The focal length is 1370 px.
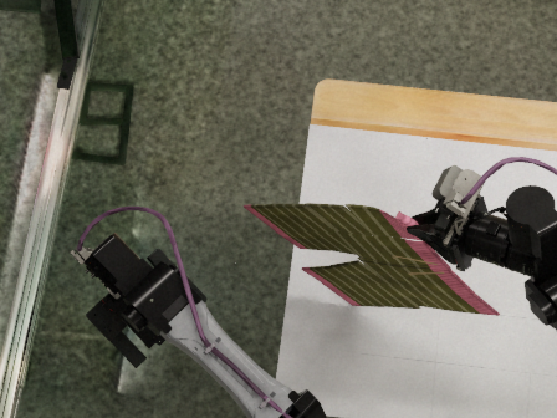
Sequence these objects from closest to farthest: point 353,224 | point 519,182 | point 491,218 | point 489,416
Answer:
point 491,218 → point 353,224 → point 489,416 → point 519,182

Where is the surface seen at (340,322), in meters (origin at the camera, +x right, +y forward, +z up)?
(0.100, 2.218, -0.184)

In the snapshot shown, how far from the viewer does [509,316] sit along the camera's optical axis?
2213 millimetres

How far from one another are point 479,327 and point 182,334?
0.684 m

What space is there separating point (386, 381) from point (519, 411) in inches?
8.47

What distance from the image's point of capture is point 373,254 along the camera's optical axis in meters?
1.947

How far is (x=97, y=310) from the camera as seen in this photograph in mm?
1880

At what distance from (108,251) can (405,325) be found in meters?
0.640

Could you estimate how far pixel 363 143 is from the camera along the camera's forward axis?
2328mm

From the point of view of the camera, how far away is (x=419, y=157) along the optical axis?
2.316 metres

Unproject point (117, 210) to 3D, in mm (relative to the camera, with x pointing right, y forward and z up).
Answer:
(-213, 1821, -3)

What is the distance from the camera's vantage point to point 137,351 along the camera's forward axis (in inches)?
74.19

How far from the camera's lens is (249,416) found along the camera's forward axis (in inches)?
66.74

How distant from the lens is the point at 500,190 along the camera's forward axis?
229.1 cm

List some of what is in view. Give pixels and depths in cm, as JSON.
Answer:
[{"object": "striped cloth", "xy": [376, 239], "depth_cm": 188.6}]

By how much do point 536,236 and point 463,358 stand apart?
0.660 metres

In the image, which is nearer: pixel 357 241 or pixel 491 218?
pixel 491 218

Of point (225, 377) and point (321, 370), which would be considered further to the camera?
point (321, 370)
